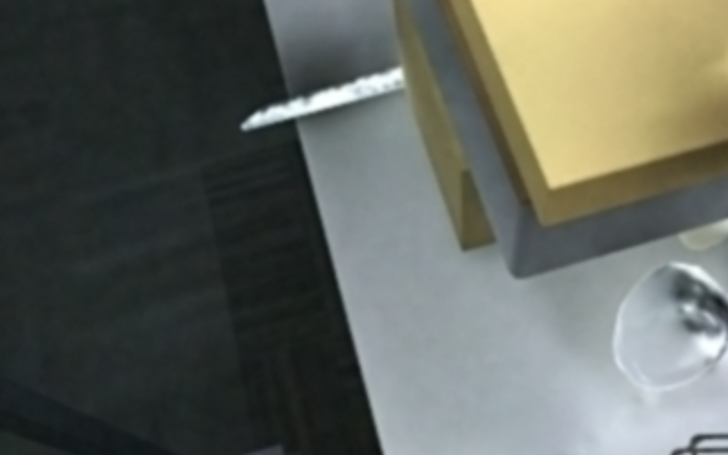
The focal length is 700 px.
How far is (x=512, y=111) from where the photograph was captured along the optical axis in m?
0.321

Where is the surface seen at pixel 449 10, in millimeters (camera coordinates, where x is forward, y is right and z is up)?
(397, 51, 121)

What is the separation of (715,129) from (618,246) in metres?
0.140

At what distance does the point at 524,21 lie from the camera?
336mm

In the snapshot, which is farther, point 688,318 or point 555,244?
point 688,318

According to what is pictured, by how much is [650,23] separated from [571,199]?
0.096m

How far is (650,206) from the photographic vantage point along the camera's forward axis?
0.385 metres

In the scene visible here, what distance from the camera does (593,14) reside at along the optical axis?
332 millimetres

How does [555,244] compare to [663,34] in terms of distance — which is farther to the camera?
[555,244]

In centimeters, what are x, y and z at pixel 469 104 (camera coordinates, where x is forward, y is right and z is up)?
(41.4, 6.5, 7.2)

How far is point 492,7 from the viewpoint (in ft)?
1.122

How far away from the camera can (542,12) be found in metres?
0.337

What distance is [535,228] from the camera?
37.3 cm

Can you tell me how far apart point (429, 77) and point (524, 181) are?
21.3cm

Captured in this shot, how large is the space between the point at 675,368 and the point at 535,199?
21.4cm

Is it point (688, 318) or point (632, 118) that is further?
point (688, 318)

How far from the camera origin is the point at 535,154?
0.304m
